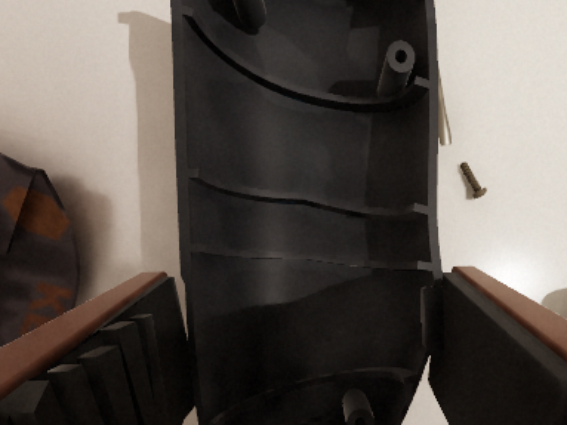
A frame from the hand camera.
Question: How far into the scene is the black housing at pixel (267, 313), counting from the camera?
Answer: about 7.6 cm

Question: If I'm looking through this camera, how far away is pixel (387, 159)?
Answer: about 7.5 cm

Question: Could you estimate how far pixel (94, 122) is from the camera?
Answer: about 12.5 cm

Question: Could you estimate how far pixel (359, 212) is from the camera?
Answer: about 7.3 cm

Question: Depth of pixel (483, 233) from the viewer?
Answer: about 10.4 cm

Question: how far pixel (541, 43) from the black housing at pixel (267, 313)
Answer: about 12.4 cm

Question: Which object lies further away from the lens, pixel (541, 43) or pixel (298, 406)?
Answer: pixel (541, 43)

